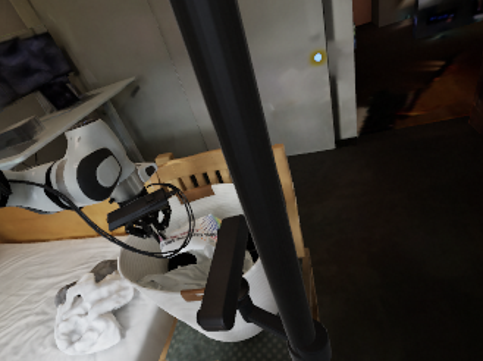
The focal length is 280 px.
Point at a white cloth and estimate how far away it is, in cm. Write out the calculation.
Pixel: (87, 335)
Edge pixels: (79, 354), (103, 278)
Apparent span = √((103 - 79)² + (354 - 278)²) = 80 px
Physical span ≈ 27.9 cm
Depth = focal length · physical span / apparent span = 280 · 27.9 / 80 = 97.7 cm
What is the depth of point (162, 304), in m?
0.652
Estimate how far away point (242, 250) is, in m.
0.370
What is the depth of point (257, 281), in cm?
63.3
